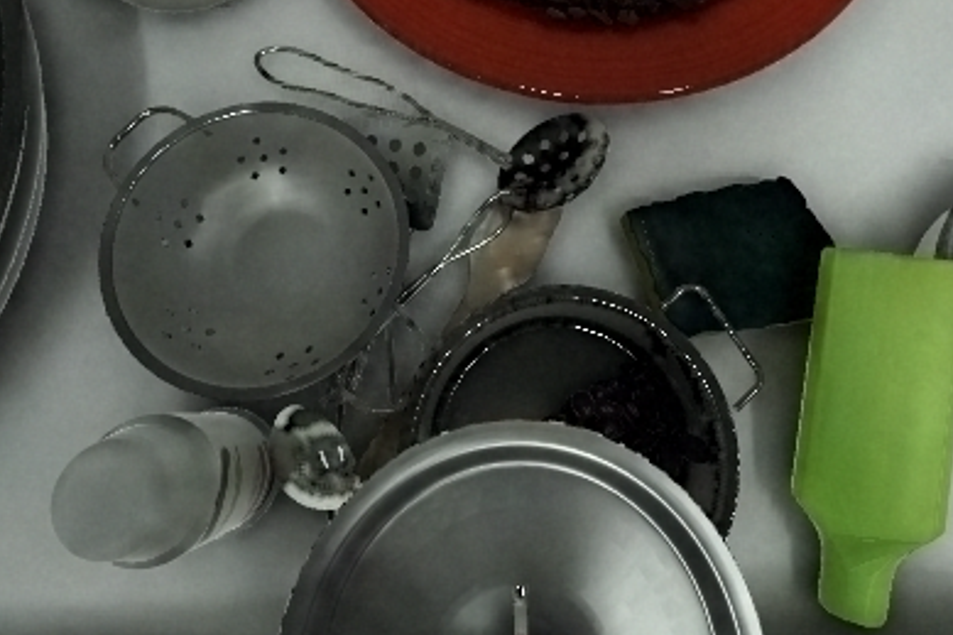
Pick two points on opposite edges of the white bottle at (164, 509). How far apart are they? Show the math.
Physical span ≈ 3.9 cm
Edge pixels: (152, 414), (172, 561)
Span in the image = √((172 − 152)² + (561 − 414)²) = 148 px
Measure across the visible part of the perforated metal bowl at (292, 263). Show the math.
Physical span ≈ 9.7 cm
Edge pixels: (100, 246), (408, 261)
Span in the image = √((408 − 100)² + (261 − 246)²) = 308 px
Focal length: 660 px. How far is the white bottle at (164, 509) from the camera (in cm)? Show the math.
Depth = focal length × physical span / span in the image = 660 × 3.9 / 148 = 17.4 cm
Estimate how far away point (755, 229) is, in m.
0.235
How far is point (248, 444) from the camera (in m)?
0.209
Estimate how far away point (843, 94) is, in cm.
26.6
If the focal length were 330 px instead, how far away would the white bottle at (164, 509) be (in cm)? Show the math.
Depth = focal length × physical span / span in the image = 330 × 3.9 / 148 = 8.7 cm
